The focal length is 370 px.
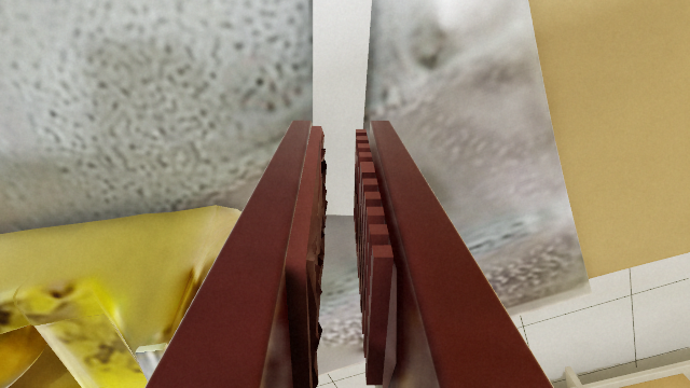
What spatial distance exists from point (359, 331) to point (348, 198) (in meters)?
0.071

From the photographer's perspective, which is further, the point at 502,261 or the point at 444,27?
the point at 502,261

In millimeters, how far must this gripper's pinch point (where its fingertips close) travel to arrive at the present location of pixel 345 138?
45

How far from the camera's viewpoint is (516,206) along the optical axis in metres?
0.140

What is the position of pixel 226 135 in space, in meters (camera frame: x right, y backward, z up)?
(-0.039, -0.123, 0.019)

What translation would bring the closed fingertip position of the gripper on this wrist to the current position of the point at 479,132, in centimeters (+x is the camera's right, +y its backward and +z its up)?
(4.6, -4.7, 1.6)

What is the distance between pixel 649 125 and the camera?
0.128 metres

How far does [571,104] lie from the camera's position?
123mm

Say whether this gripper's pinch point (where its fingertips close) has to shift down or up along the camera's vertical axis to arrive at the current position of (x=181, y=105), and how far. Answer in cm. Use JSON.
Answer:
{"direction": "up", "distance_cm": 2.4}

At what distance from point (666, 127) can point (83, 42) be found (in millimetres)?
189

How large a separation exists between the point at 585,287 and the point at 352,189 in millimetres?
114

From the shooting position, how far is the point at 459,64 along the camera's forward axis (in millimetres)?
115

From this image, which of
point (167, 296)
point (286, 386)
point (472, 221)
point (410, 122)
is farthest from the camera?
point (472, 221)

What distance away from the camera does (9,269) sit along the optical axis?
4.45 inches

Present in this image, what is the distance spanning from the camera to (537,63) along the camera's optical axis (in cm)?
11.6

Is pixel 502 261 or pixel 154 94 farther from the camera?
pixel 502 261

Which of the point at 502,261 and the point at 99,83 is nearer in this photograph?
the point at 99,83

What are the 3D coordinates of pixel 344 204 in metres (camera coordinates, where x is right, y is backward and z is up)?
(0.000, -0.133, -0.004)

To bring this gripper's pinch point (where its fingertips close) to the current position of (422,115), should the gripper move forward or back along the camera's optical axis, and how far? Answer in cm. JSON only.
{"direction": "forward", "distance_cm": 4.4}

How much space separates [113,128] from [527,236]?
15.4cm

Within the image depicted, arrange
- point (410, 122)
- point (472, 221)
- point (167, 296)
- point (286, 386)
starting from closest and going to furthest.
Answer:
point (286, 386)
point (167, 296)
point (410, 122)
point (472, 221)

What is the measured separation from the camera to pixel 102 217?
0.446ft

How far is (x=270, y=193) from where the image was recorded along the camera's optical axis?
4.6 centimetres

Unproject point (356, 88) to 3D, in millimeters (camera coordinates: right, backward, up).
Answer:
(3, -113, 32)

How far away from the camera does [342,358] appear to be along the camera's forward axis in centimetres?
17.7

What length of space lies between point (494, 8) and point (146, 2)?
9.9 cm

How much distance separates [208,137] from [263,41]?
0.036 m
